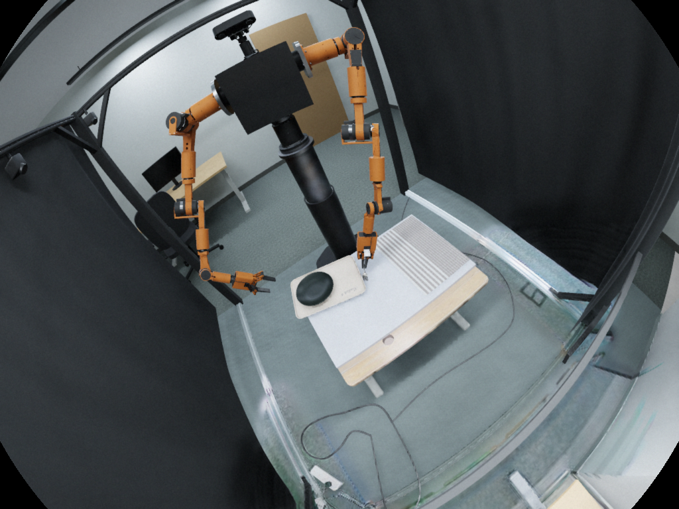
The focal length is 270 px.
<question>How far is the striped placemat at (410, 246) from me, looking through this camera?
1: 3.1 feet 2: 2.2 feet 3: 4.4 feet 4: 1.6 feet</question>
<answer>3: 4.4 feet</answer>
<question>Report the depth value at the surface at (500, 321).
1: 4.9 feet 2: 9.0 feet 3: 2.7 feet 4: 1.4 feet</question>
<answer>1: 4.9 feet</answer>
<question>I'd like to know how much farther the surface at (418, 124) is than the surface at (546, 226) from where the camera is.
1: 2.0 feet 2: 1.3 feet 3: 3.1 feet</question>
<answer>1: 2.0 feet</answer>
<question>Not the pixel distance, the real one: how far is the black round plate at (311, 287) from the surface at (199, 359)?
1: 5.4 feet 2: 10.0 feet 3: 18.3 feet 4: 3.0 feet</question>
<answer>4: 3.0 feet</answer>
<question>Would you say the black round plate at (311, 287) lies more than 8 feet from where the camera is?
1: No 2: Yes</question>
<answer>1: No</answer>
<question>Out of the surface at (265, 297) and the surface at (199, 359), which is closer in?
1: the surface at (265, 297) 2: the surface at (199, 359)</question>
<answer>2: the surface at (199, 359)</answer>
